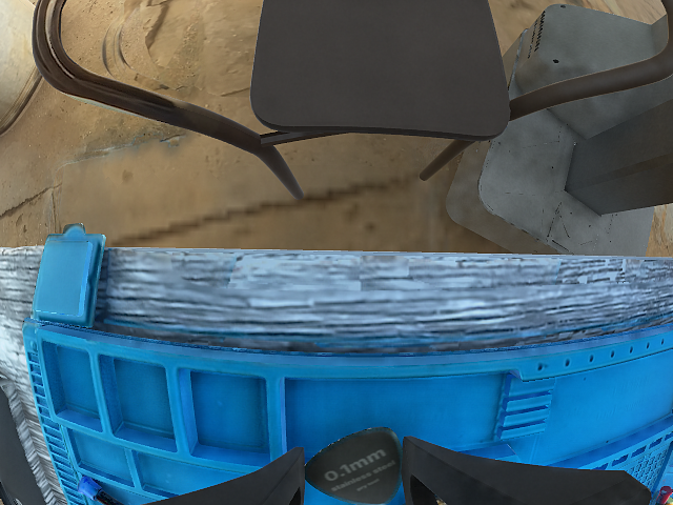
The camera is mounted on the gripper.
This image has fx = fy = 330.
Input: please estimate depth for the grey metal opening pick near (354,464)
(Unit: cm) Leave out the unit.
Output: 9.2
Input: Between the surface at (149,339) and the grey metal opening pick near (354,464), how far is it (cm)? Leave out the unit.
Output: 9.6
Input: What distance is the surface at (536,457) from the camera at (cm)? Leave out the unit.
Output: 12.0
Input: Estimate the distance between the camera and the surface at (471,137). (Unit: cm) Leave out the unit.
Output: 36.8
